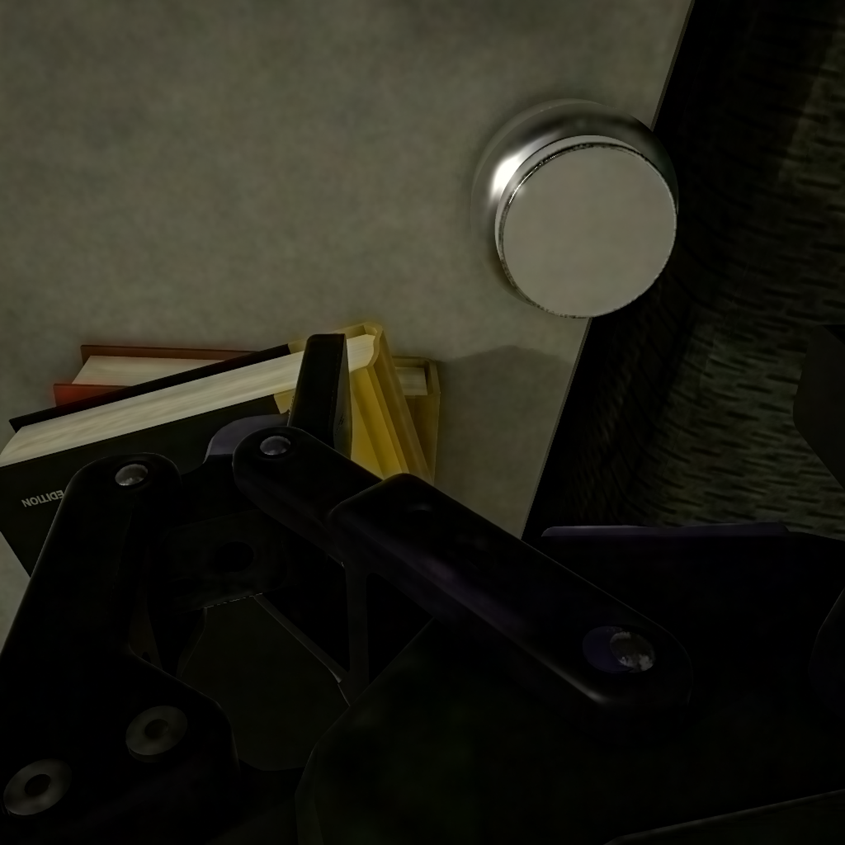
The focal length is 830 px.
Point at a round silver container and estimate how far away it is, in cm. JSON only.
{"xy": [594, 200], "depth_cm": 28.9}
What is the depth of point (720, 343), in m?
0.443
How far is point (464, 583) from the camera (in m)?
0.084
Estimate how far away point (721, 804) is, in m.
0.069
